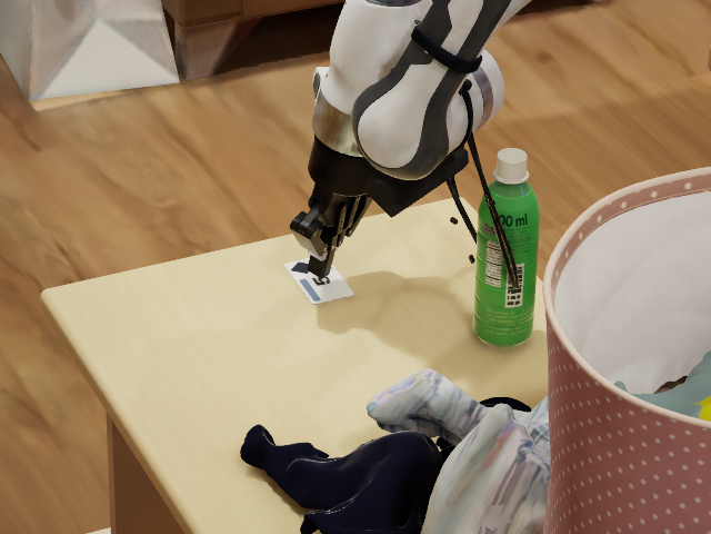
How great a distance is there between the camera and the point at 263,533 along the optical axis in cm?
255.8

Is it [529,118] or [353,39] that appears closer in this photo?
[353,39]

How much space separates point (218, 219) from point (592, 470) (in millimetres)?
1882

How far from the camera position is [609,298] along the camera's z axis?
2220 mm

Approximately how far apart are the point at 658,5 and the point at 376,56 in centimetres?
183.1

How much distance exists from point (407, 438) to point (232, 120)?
166.0 centimetres

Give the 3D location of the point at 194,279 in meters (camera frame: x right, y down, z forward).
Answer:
(-0.170, 0.014, 2.923)

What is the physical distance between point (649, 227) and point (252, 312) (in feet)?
2.470

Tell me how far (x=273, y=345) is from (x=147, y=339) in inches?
5.12

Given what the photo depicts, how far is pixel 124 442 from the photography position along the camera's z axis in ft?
9.313

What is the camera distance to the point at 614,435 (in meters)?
2.001

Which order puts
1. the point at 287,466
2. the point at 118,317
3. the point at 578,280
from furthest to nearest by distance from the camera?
the point at 118,317, the point at 287,466, the point at 578,280

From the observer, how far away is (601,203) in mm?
2163

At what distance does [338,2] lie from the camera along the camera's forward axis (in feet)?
13.951

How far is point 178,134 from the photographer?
160.64 inches

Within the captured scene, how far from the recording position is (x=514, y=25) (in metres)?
4.393

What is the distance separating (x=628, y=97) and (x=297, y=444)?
170.5 cm

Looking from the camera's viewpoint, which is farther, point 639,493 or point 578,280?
point 578,280

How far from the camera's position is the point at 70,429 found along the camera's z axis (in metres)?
3.448

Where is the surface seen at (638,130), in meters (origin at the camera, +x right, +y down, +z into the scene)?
(0.421, -0.203, 4.112)

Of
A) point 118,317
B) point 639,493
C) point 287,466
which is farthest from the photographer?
point 118,317

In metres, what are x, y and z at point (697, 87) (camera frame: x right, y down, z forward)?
(0.524, -0.275, 4.229)

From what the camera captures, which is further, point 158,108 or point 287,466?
point 158,108
